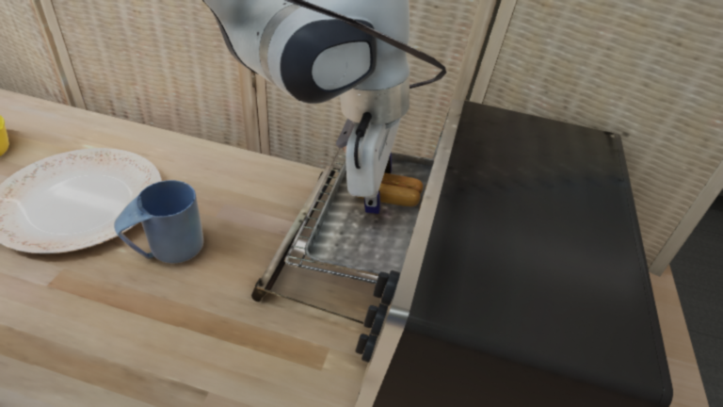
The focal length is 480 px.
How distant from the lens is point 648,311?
45.2cm

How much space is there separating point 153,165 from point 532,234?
65.1 cm

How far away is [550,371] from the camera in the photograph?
40.9 cm

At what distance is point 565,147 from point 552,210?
13.9cm

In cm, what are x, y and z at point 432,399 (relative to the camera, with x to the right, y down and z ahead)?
(7.3, 20.1, 49.1)

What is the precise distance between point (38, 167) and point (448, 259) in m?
0.739

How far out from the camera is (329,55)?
1.554 feet

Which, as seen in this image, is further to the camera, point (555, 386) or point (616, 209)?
point (616, 209)

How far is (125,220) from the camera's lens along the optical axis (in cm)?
65.0

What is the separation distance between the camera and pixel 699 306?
1.770 meters

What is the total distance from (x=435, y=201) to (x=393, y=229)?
12.9 centimetres

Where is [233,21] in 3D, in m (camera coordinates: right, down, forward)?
(-0.141, -0.202, 0.531)

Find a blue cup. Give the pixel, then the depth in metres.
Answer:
(157, 206), 0.720 metres

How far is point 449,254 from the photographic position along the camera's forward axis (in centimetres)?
48.3

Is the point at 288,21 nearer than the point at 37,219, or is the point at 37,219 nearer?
the point at 288,21

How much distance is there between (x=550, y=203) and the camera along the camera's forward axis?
0.555 m

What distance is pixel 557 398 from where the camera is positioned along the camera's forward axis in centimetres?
42.9

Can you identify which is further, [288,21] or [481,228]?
[481,228]
